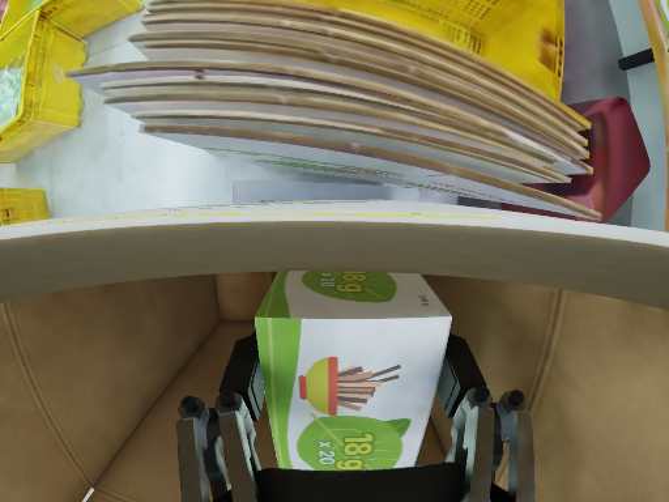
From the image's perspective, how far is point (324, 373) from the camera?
10.9cm

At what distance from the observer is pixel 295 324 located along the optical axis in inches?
4.05

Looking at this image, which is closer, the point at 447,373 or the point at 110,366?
the point at 447,373

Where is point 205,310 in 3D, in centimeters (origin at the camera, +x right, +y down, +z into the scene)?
(-19.4, 9.0, 42.1)

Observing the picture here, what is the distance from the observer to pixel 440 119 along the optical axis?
0.801ft

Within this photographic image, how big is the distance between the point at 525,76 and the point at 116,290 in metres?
0.696

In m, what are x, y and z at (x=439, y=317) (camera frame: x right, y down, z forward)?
(0.038, 0.024, 0.103)

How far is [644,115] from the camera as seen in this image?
64.8cm

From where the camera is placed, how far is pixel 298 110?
0.845 ft

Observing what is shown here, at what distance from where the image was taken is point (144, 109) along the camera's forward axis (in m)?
0.265

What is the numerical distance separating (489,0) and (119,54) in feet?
3.694

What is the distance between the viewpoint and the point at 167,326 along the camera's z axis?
0.311 metres

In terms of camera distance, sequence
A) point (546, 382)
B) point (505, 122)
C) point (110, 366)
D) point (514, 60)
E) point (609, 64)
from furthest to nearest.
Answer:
point (609, 64) > point (514, 60) > point (505, 122) > point (110, 366) > point (546, 382)

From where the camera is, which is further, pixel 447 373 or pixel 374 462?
pixel 374 462

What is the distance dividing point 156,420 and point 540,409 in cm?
32.0

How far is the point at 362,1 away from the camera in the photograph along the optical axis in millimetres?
575

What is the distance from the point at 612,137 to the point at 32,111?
1.486m
